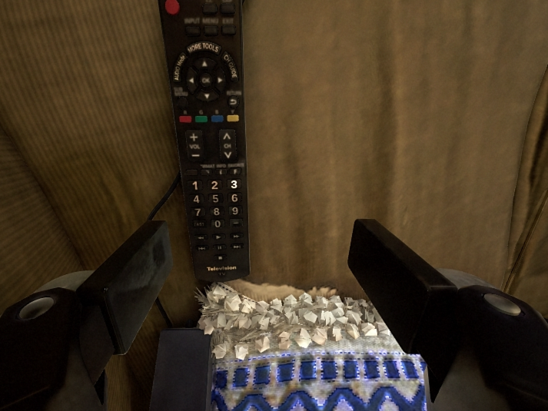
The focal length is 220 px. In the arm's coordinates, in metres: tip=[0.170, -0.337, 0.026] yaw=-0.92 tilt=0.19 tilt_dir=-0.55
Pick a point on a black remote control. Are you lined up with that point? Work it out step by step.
Black remote control: at (201, 8)
Going straight down, the gripper lands at: (238, 188)
Error right in the image ≈ -0.020 m
Error up in the image ≈ 0.111 m
Image right, in the arm's axes = (cos(yaw), sin(yaw)) = (cos(-0.92), sin(-0.92)) = (0.606, -0.796)
Image up, in the arm's axes = (-sin(yaw), cos(yaw)) = (0.796, 0.606)
Move = error right × image right + error up × image up = -0.020 × (0.606, -0.796) + 0.111 × (0.796, 0.606) = (0.076, 0.083) m
Goal = tip + move = (0.170, -0.337) + (0.076, 0.083) = (0.246, -0.254) m
Distance to move = √(0.076² + 0.083²) = 0.113 m
Lined up (within 0.02 m)? 0.113 ≥ 0.02, so no
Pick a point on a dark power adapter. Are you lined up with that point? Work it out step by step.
Dark power adapter: at (192, 392)
Going straight down, the gripper lands at: (238, 188)
Error right in the image ≈ -0.045 m
Error up in the image ≈ -0.173 m
Image right, in the arm's axes = (cos(yaw), sin(yaw)) = (cos(-0.92), sin(-0.92)) = (0.606, -0.796)
Image up, in the arm's axes = (-sin(yaw), cos(yaw)) = (0.796, 0.606)
Move = error right × image right + error up × image up = -0.045 × (0.606, -0.796) + (-0.173) × (0.796, 0.606) = (-0.165, -0.069) m
Goal = tip + move = (0.170, -0.337) + (-0.165, -0.069) = (0.005, -0.406) m
Distance to move = √((-0.165)² + (-0.069)²) = 0.179 m
Lined up (within 0.02 m)? 0.179 ≥ 0.02, so no
